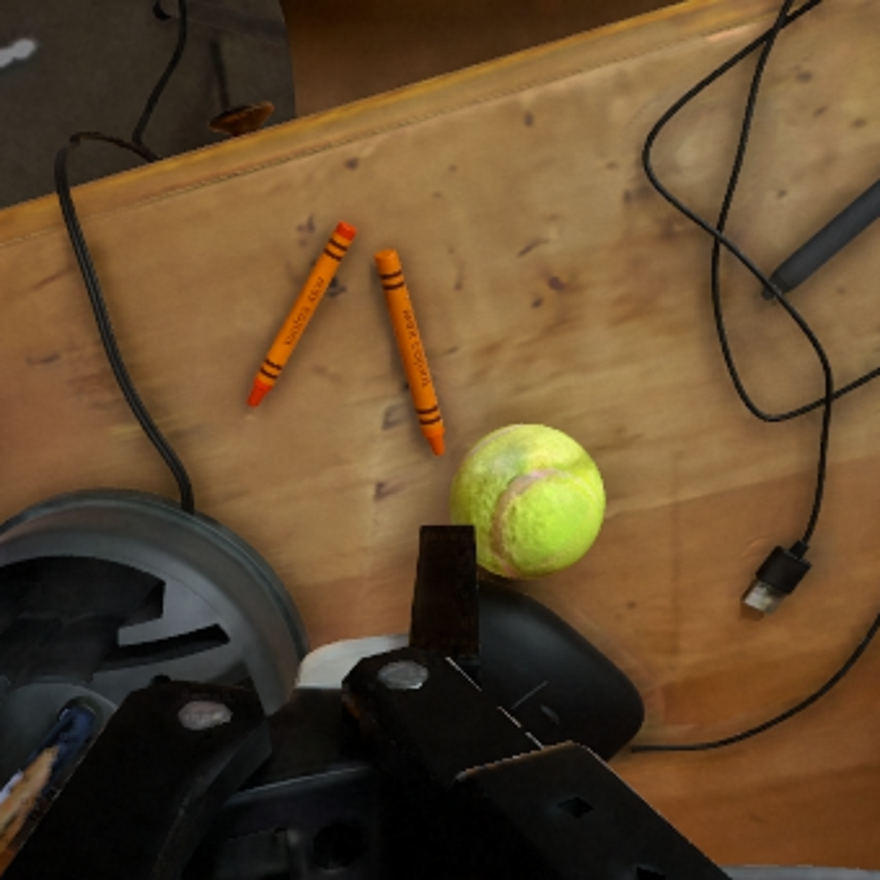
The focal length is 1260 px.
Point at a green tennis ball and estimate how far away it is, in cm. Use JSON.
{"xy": [542, 487], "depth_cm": 48.2}
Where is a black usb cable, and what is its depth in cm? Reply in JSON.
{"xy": [785, 570], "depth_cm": 53.6}
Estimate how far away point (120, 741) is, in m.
0.11
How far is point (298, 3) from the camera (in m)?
0.81
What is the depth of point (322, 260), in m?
0.51
